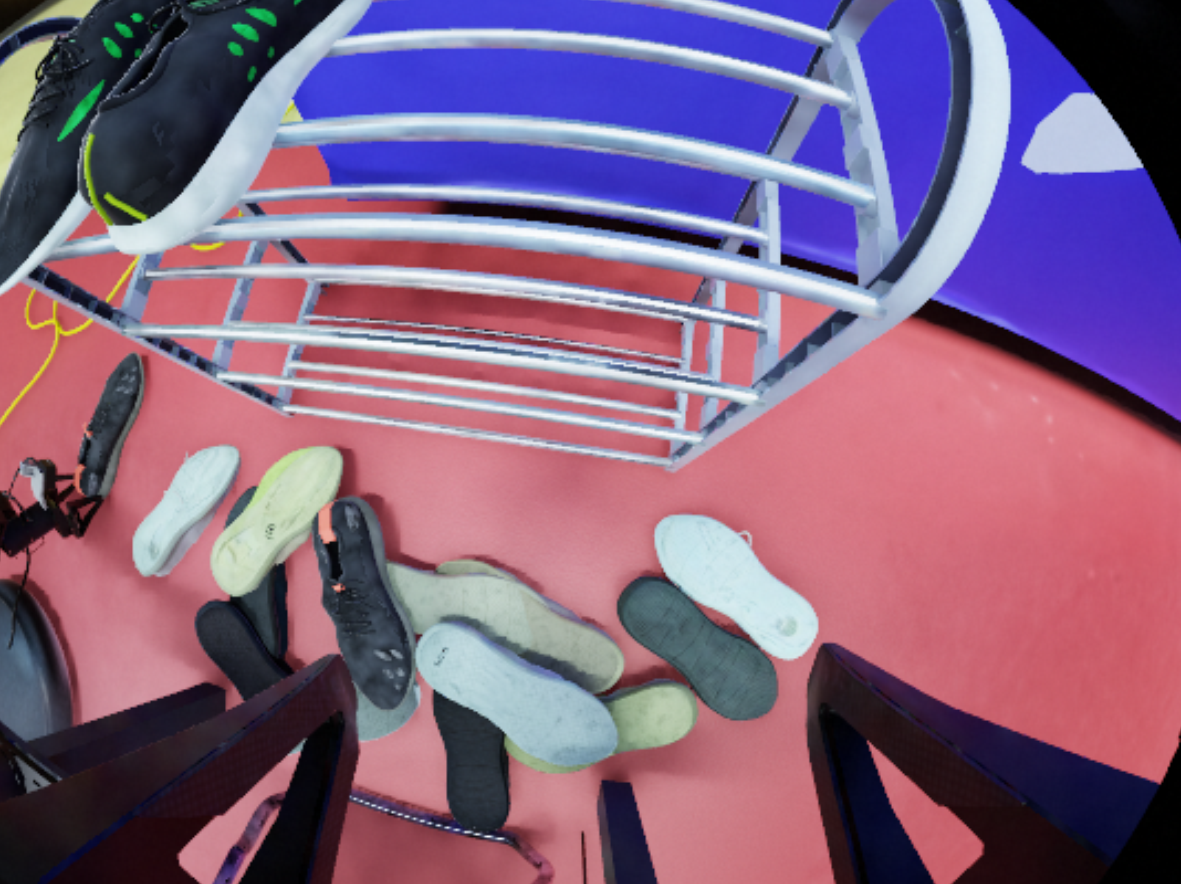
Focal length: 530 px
Prompt: how wide would u say the white laced shoe located at x=724, y=555 is
A) 28 in B) 14 in C) 7 in D) 3 in
Response: D

Prompt: depth from camera for the white laced shoe located at x=724, y=555
A) 26 in B) 43 in
Response: A

Prompt: the depth at the beige shoe located at x=500, y=615?
A) 47 in B) 25 in C) 85 in
Response: B

Prompt: Depth estimate for the grey metal shoe rack, please.
A) 54 in B) 11 in C) 25 in D) 5 in
Response: D

